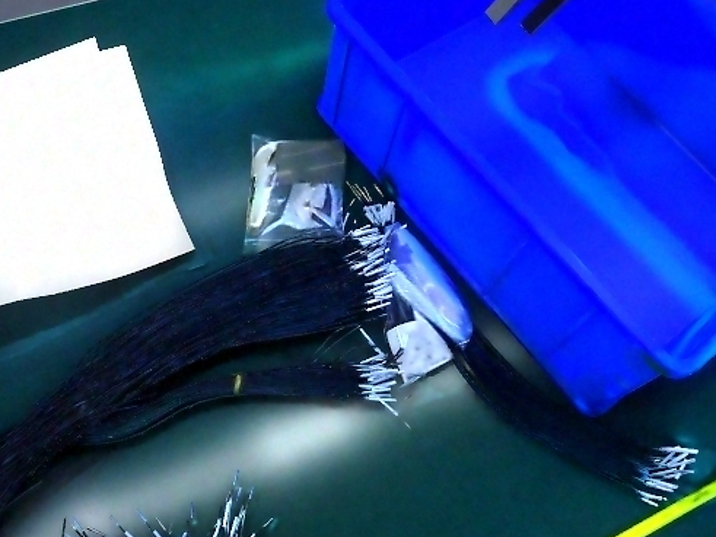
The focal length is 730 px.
the spot at pixel (337, 467) depth value (cm) = 59
distance the spot at pixel (301, 24) to the spot at pixel (229, 305) (cm) = 35
the spot at pixel (301, 24) z-depth (cm) = 79
foreground pick, the spot at pixel (108, 342) vs the spot at pixel (120, 64) = spot at pixel (108, 342)
distance between the spot at pixel (78, 64) and the spot at pixel (337, 467) (cm) = 47
depth to the spot at pixel (229, 305) (cm) = 61
spatial distance the spot at pixel (120, 64) to the spot at pixel (108, 342) (cm) = 29
